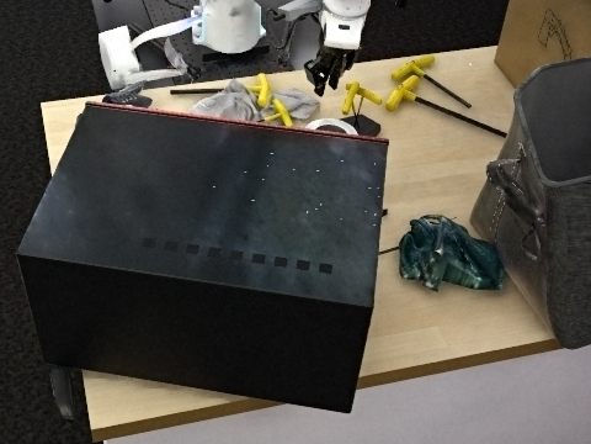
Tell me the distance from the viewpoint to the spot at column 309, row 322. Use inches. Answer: Around 45 inches.
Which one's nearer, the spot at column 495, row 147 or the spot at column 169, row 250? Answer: The spot at column 169, row 250.
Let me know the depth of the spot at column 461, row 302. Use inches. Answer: Around 59 inches.
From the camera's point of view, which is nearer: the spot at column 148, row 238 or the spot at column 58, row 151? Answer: The spot at column 148, row 238.
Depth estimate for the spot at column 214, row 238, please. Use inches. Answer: Around 46 inches.
